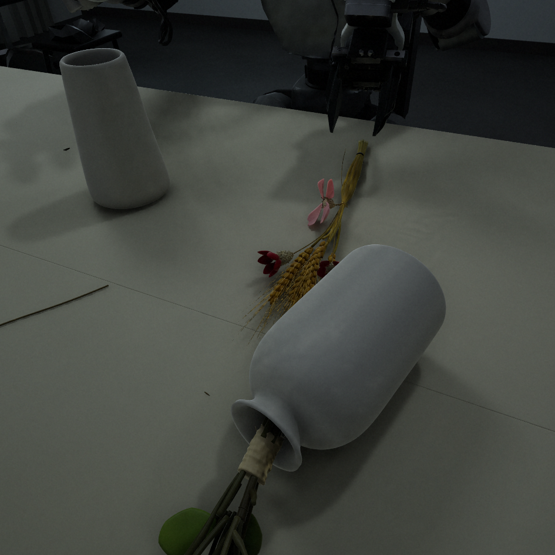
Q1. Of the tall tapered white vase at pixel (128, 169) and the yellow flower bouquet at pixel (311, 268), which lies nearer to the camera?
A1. the yellow flower bouquet

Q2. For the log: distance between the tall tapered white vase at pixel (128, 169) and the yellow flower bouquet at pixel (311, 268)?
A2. approx 8.5 inches

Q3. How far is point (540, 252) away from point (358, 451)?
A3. Looks like 10.0 inches.

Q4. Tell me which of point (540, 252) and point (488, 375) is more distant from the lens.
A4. Point (540, 252) sits farther back.

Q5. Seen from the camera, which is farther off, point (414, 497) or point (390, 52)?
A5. Point (390, 52), it's more distant.

